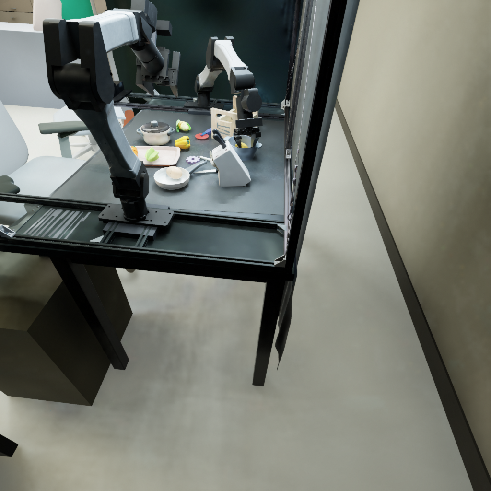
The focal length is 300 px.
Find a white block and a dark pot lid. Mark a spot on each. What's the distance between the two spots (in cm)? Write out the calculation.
White block: at (235, 166), depth ~ 96.2 cm
Dark pot lid: at (146, 127), depth ~ 119.7 cm
Offset across the image ~ 42.6 cm
Depth offset = 119.7 - 96.2 = 23.5 cm
Total distance = sqrt(offset across the image**2 + depth offset**2) = sqrt(42.6**2 + 23.5**2) = 48.7 cm
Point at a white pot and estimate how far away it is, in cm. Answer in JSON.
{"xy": [149, 140], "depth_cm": 120.1}
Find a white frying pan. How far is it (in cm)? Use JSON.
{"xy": [161, 180], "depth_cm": 102.7}
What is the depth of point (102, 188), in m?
0.982
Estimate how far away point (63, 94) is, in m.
0.542
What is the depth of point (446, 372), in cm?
125.5
